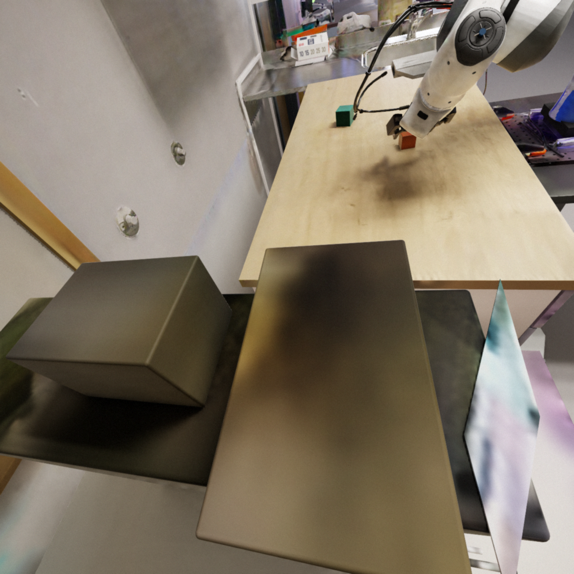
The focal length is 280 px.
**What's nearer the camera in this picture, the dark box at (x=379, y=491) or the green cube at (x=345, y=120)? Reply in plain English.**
The nearer to the camera, of the dark box at (x=379, y=491) and the green cube at (x=345, y=120), is the dark box.

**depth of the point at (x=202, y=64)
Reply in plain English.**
From where the picture was taken, the point at (x=202, y=64) is about 113.5 cm away.

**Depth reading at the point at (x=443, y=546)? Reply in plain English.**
The distance between the lens and the point at (x=443, y=546) is 8.2 cm.

